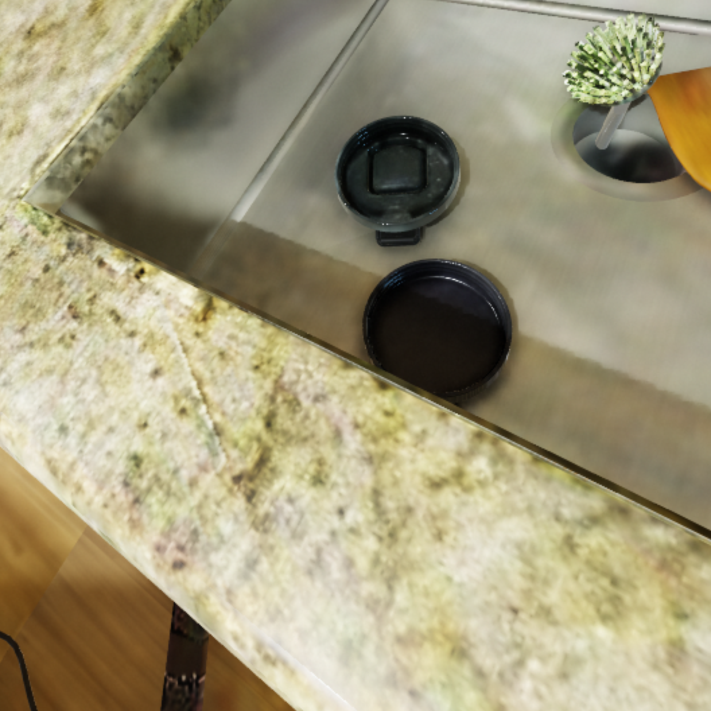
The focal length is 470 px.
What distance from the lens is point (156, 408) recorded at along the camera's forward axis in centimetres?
17.1

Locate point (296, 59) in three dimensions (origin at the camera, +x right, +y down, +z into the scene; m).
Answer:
(-0.053, -0.257, 0.344)

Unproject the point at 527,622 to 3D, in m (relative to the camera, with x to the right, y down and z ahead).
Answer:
(0.042, 0.063, 0.143)

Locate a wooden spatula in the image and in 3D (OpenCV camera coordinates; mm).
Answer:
(706,119), at (245, -177, 324)

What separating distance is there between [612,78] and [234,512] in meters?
0.38

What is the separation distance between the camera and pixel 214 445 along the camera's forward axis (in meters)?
0.17

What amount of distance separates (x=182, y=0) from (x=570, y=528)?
0.32 metres

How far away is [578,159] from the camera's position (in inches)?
13.60

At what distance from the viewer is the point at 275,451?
0.16 m

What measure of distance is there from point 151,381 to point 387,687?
11.7 cm

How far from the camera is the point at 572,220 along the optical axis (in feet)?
1.10

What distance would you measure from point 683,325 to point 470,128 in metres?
0.21

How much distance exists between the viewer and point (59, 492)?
173 mm

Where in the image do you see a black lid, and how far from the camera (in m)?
(445, 325), 0.325 m

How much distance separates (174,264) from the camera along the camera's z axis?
33.8 cm

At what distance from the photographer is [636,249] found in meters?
0.33
